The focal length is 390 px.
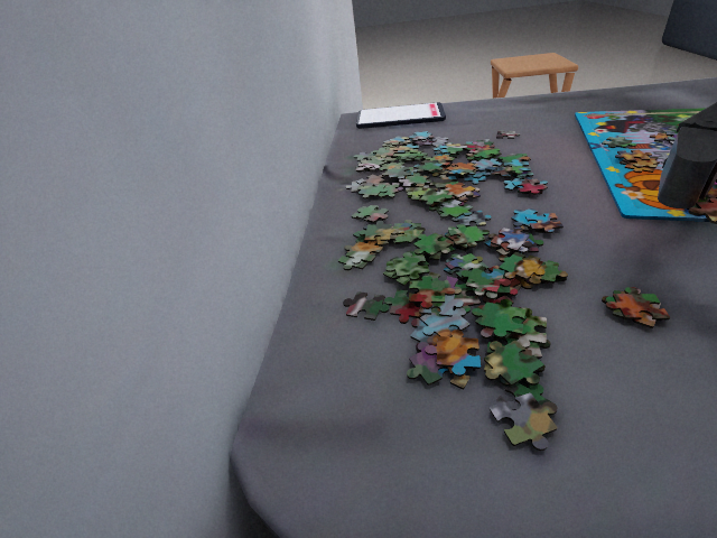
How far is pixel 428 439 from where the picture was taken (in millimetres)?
219

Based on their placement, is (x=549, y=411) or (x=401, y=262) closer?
(x=549, y=411)

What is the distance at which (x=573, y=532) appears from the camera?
0.18 m

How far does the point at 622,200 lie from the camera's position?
383mm

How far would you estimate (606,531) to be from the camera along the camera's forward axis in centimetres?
17.6

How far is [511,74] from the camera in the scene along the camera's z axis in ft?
5.99

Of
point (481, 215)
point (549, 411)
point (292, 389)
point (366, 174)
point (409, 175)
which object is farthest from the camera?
point (366, 174)

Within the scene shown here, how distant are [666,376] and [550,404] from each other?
7.6 centimetres

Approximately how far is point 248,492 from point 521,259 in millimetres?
257

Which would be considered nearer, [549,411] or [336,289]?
[549,411]

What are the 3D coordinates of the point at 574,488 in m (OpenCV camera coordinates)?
(0.105, 0.107, 0.192)

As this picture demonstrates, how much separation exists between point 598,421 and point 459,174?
31.2 centimetres

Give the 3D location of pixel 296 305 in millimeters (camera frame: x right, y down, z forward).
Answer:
(-51, 30, 320)

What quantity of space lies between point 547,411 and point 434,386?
0.06m

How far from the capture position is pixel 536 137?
0.54 meters

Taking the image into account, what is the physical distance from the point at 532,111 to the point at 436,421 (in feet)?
1.88

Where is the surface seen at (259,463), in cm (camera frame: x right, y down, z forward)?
(-5.5, 10.9, 21.9)

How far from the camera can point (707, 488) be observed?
0.608ft

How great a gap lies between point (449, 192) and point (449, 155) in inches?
4.39

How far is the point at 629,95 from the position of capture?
0.63 m

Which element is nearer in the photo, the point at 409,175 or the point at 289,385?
the point at 289,385

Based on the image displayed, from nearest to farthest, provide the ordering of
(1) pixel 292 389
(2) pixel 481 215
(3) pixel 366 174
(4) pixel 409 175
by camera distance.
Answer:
(1) pixel 292 389 → (2) pixel 481 215 → (4) pixel 409 175 → (3) pixel 366 174

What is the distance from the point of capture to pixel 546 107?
635 millimetres
